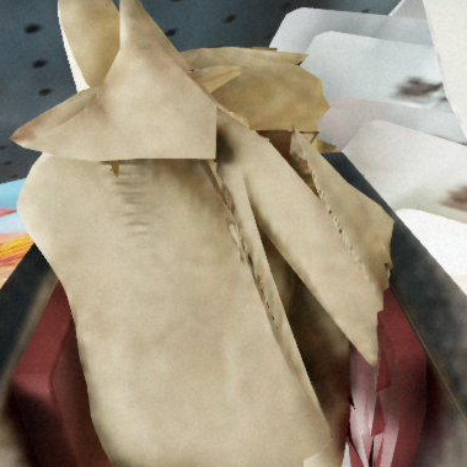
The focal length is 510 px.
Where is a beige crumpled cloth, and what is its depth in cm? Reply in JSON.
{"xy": [219, 444], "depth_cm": 3.9}
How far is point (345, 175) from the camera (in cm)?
6.5
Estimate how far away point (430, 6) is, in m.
0.115
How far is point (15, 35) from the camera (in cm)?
18.9
